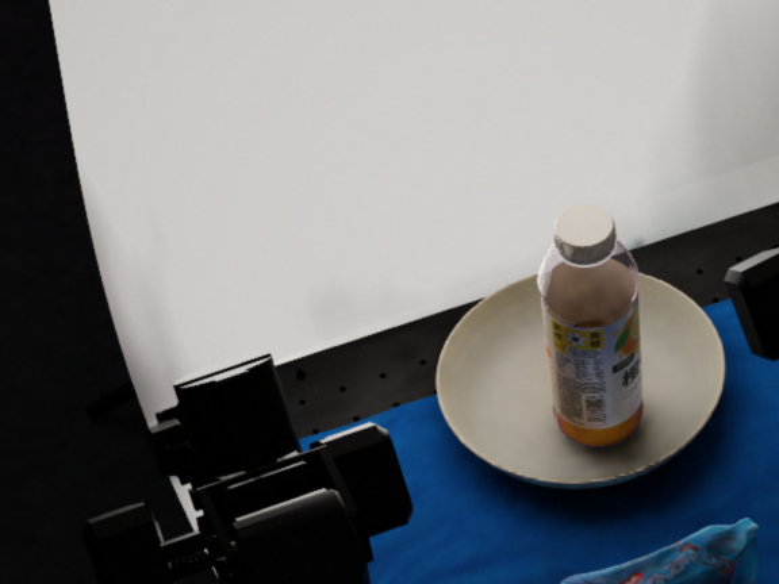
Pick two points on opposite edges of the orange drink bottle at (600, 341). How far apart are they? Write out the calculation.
Real size ≈ 6.4 cm
Endpoints: (546, 344), (640, 340)
Size in the image = √((640 − 546)² + (344 − 340)²) = 94 px
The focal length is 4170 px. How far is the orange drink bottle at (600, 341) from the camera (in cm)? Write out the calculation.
Distance from the camera = focal length × real size / size in the image = 4170 × 6.4 / 94 = 283.9 cm
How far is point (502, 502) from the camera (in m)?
2.84
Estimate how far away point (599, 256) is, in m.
2.73
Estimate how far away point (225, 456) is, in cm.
229.4
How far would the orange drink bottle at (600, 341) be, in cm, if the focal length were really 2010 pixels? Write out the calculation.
Distance from the camera = focal length × real size / size in the image = 2010 × 6.4 / 94 = 136.9 cm
